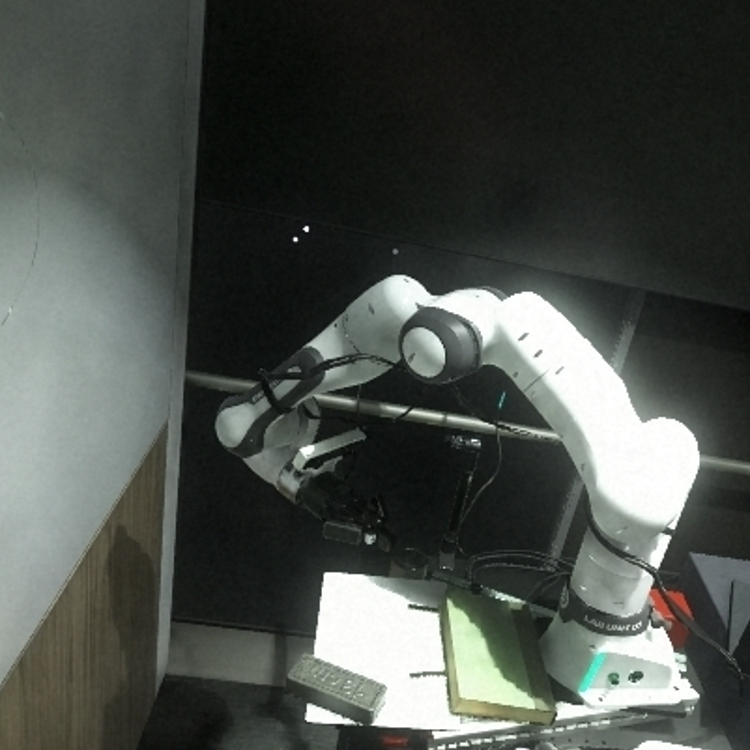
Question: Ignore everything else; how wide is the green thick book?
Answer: Approx. 14.7 cm.

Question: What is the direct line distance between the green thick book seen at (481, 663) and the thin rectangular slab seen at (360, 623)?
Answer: Approx. 19.7 cm.

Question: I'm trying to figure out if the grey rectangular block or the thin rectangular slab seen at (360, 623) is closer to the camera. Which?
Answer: The grey rectangular block.

